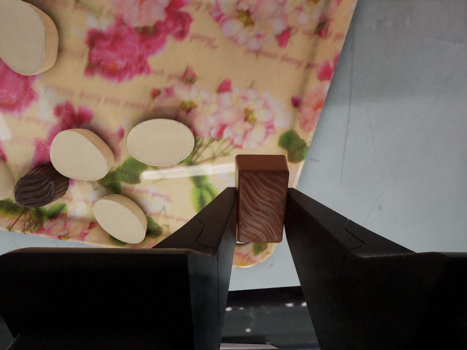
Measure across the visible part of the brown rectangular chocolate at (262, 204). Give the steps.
Physical size ≈ 3.7 cm
Edges: (262, 154), (262, 242)
Size in pixels = 242 - 154 = 88 px
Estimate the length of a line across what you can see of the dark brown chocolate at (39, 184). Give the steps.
Physical size ≈ 2.6 cm
Edges: (32, 168), (48, 203)
Size in pixels = √((48 - 32)² + (203 - 168)²) = 38 px
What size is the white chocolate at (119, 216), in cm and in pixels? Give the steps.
Physical size ≈ 3.9 cm
Edges: (99, 199), (144, 237)
Size in pixels = √((144 - 99)² + (237 - 199)²) = 59 px
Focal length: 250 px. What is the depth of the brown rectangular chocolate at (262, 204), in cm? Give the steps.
Depth = focal length · physical size / size in pixels = 250 · 3.7 / 88 = 10.5 cm
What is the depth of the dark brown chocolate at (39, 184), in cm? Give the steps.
Depth = focal length · physical size / size in pixels = 250 · 2.6 / 38 = 17.1 cm
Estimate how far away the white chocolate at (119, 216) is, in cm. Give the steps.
Depth = focal length · physical size / size in pixels = 250 · 3.9 / 59 = 16.5 cm
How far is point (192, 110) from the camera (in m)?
0.153
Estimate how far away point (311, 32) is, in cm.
13.5
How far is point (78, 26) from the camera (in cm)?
13.6
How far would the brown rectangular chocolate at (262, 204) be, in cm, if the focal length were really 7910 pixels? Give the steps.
Depth = focal length · physical size / size in pixels = 7910 · 3.7 / 88 = 332.6 cm
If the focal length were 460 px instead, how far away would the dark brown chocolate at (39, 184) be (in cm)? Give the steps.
Depth = focal length · physical size / size in pixels = 460 · 2.6 / 38 = 31.5 cm
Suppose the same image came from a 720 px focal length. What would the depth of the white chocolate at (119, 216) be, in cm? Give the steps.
Depth = focal length · physical size / size in pixels = 720 · 3.9 / 59 = 47.6 cm
